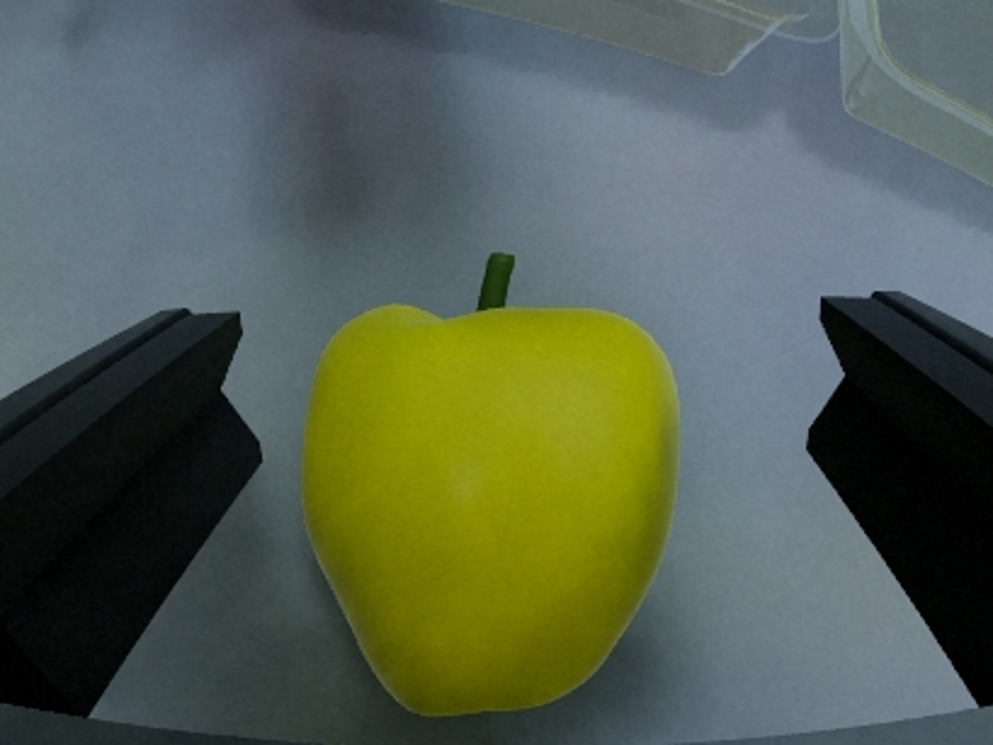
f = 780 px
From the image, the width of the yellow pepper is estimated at 2.8 in.
